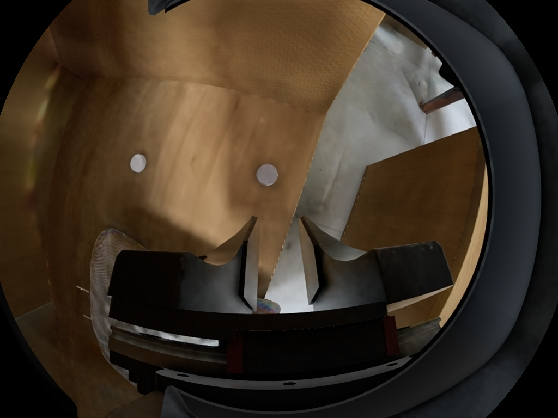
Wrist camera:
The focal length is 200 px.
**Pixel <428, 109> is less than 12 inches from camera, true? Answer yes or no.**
No

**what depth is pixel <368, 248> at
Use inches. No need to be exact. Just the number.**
16

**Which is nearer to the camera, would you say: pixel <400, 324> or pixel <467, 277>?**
pixel <467, 277>

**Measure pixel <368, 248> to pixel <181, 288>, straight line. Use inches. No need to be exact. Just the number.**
17

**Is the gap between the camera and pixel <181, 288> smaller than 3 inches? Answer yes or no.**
Yes

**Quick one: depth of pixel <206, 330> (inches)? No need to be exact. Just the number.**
1

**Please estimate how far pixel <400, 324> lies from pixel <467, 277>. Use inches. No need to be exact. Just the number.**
4

